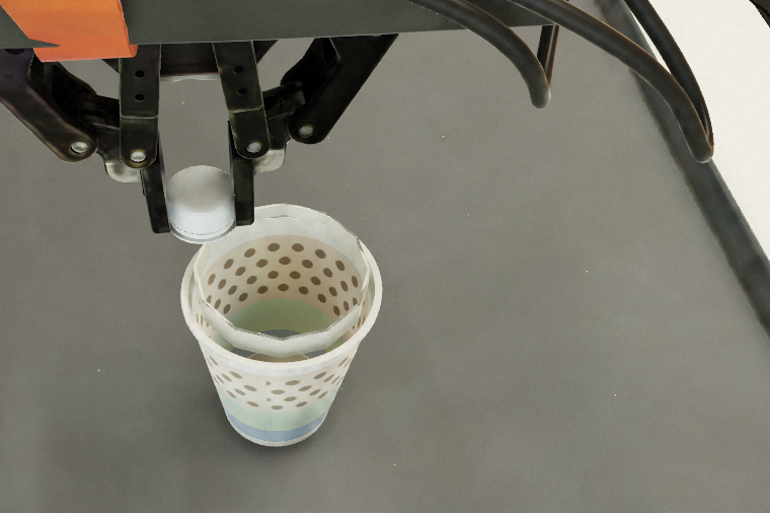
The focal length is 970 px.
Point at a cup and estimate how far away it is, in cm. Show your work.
Position in the image: (277, 287)
Endpoints: (223, 406), (323, 212)
Span in the image = sqrt((323 - 223)^2 + (406 - 212)^2) = 218 px
True span: about 10.8 cm
Depth = focal length * true span / span in the image = 970 * 10.8 / 218 = 48.1 cm
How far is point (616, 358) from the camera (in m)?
0.57
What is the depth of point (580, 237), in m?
0.63
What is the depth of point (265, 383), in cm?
42.8
